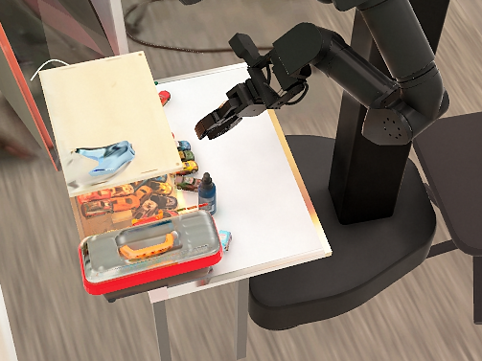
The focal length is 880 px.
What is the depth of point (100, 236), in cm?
176.8
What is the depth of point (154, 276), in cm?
177.3
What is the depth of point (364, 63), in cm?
170.5
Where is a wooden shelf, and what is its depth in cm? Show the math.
Pixel: (89, 106)
Endpoints: (50, 121), (158, 94)
Size in the image = sqrt((158 - 50)^2 + (121 - 94)^2) = 111 px
True size ≈ 22.2 cm
Distance = focal length * true size / size in the image = 880 * 22.2 / 111 = 176.0 cm
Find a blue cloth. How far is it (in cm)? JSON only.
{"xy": [122, 154], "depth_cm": 172.6}
